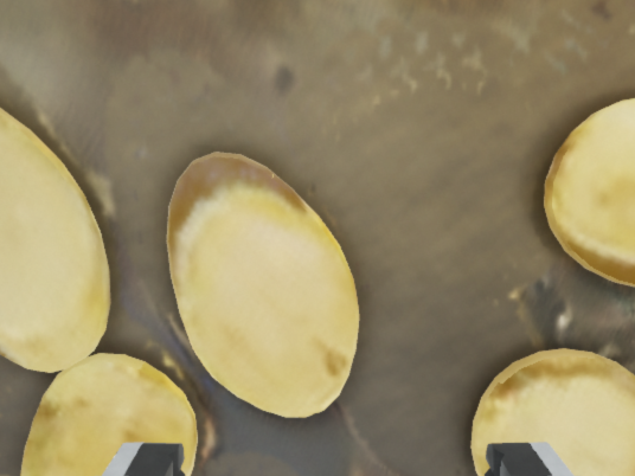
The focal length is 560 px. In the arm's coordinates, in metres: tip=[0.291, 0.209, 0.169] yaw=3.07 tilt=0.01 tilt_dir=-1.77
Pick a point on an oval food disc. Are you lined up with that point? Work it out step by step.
Oval food disc: pixel (249, 319)
Spot straight below the gripper: (328, 362)
Offset right in the image ≈ -0.029 m
Offset up in the image ≈ 0.019 m
Image right, in the arm's axes = (cos(yaw), sin(yaw)) = (cos(3.07), sin(3.07)) = (-0.997, 0.072)
Image up, in the arm's axes = (-sin(yaw), cos(yaw)) = (-0.072, -0.997)
Move = offset right * image right + offset up * image up = -0.029 * (-0.997, 0.072) + 0.019 * (-0.072, -0.997) = (0.028, -0.021) m
Goal = tip + move = (0.291, 0.209) + (0.028, -0.021) = (0.319, 0.188) m
Distance to move = sqrt(0.028^2 + (-0.021)^2) = 0.035 m
Lined up (within 0.02 m)? 0.035 >= 0.02, so no
